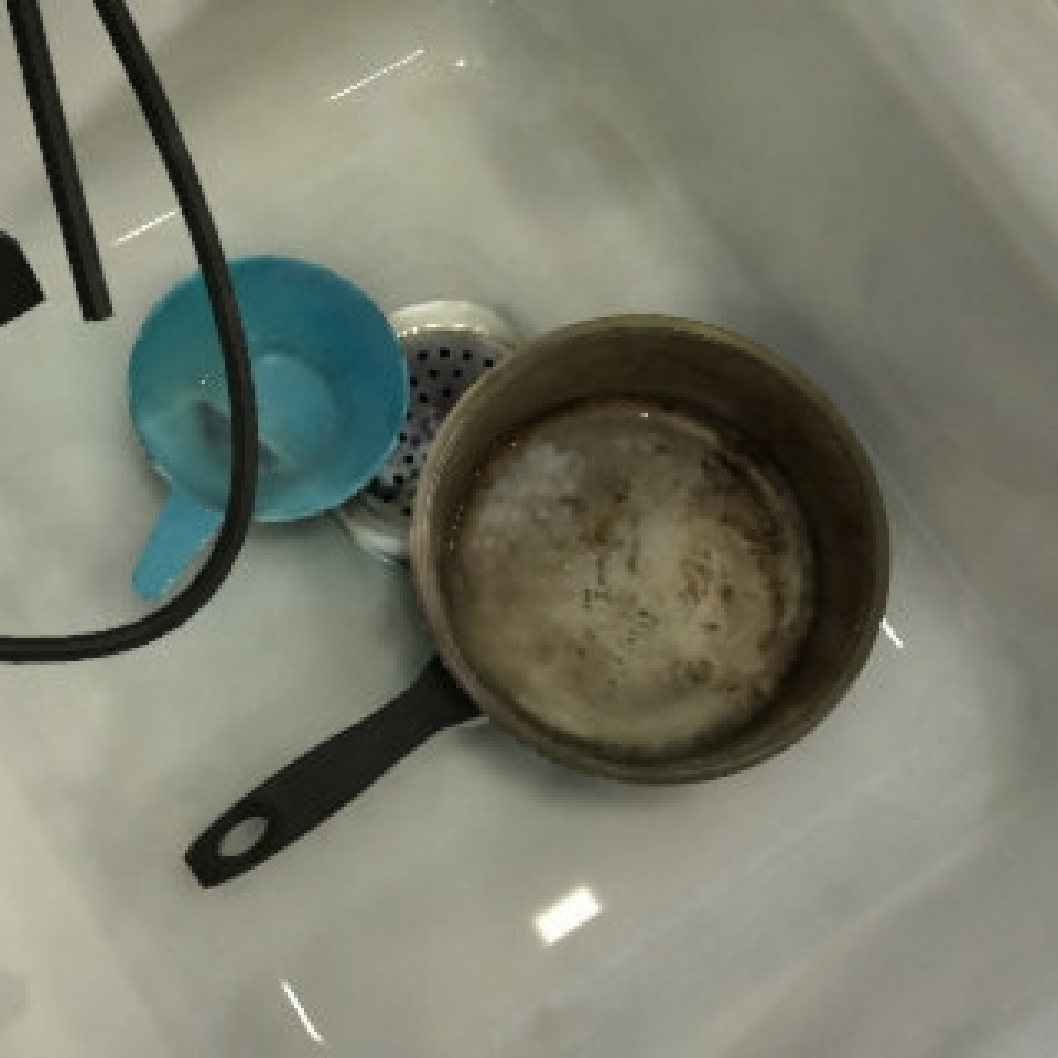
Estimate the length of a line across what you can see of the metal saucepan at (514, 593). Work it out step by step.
Physical size ≈ 13.0 cm
Edges: (470, 387), (550, 760)
Size in pixels = √((550 - 470)² + (760 - 387)²) = 381 px
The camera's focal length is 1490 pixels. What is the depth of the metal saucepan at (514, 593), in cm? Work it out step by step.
Distance from the camera = focal length · physical size / size in pixels = 1490 · 13.0 / 381 = 50.8 cm
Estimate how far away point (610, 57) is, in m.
0.584
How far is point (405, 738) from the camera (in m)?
0.492
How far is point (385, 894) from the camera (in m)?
0.524
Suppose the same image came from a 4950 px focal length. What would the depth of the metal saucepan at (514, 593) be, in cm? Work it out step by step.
Distance from the camera = focal length · physical size / size in pixels = 4950 · 13.0 / 381 = 168.9 cm
